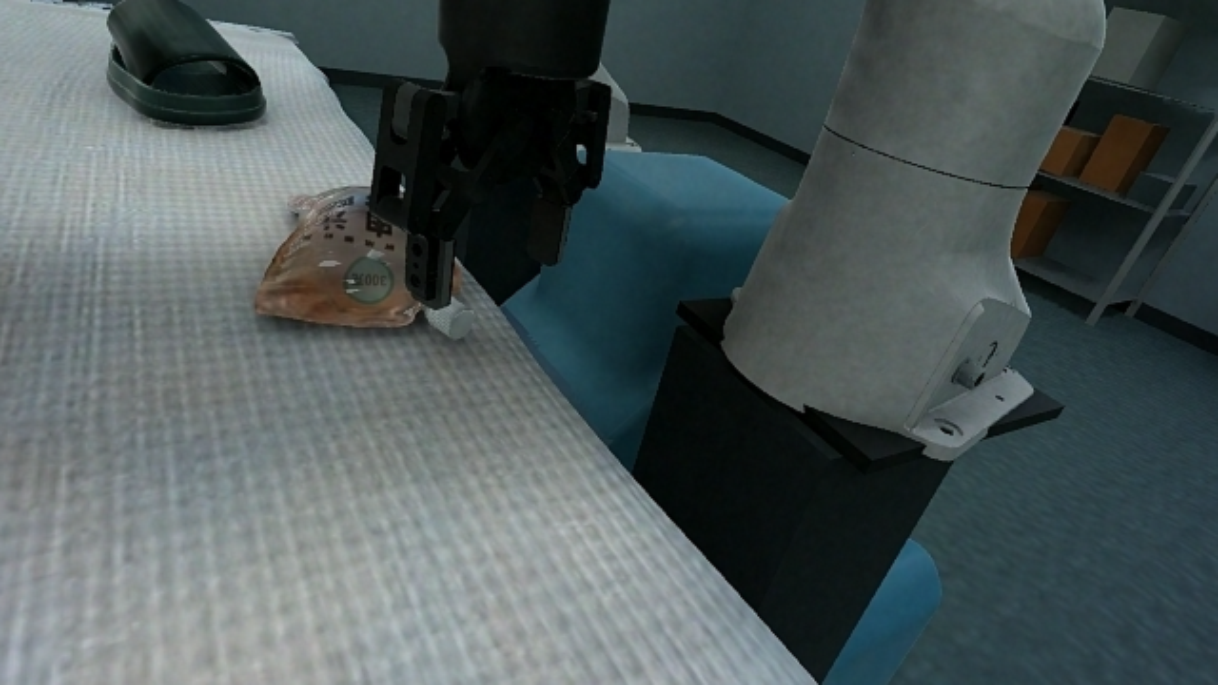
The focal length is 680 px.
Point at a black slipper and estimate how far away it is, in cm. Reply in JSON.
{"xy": [195, 84], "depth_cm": 62.7}
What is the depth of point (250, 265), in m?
0.392
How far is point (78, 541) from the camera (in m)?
0.216
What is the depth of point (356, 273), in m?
0.374
